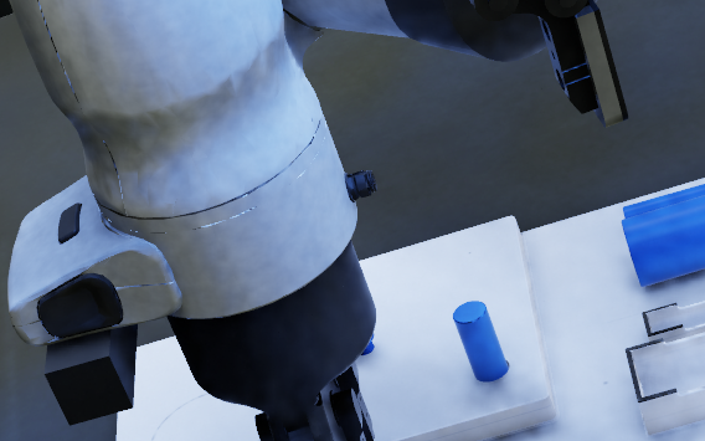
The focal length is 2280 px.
From the viewpoint of this photo, the blue peg at pixel x=475, y=340 is 103.1 cm away.
From the viewpoint of this photo, the surface at x=598, y=50 is 61.3 cm away.
From the viewpoint of this photo, the large blue cylinder at pixel x=674, y=247 is 106.5 cm away.
From the viewpoint of this photo, the surface at x=587, y=67 is 62.0 cm away.
